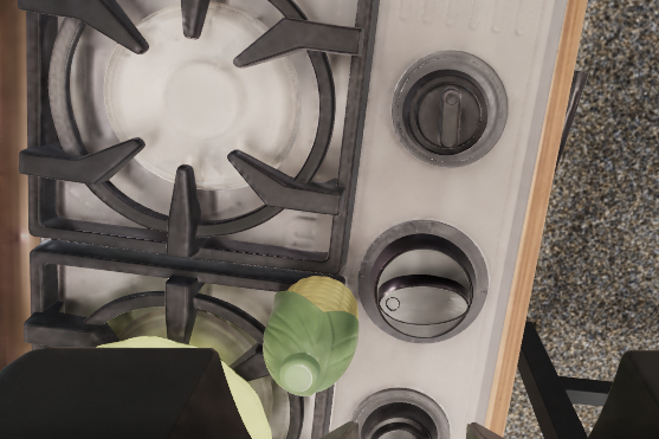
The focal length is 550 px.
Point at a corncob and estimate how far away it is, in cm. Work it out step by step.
Pixel: (320, 312)
Edges: (310, 276), (310, 396)
Apparent size = 396 − 276 = 120 px
True size ≈ 4.8 cm
Depth = focal length × true size ÷ apparent size = 550 × 4.8 ÷ 120 = 22.0 cm
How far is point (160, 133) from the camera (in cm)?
22.7
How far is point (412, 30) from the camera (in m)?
0.223
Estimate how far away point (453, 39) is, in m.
0.223
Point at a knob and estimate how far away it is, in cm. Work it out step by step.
Pixel: (424, 276)
Edges: (384, 247), (460, 322)
Apparent size = √((460 − 384)² + (322 − 247)²) = 107 px
True size ≈ 4.7 cm
Depth = focal length × true size ÷ apparent size = 550 × 4.7 ÷ 107 = 24.2 cm
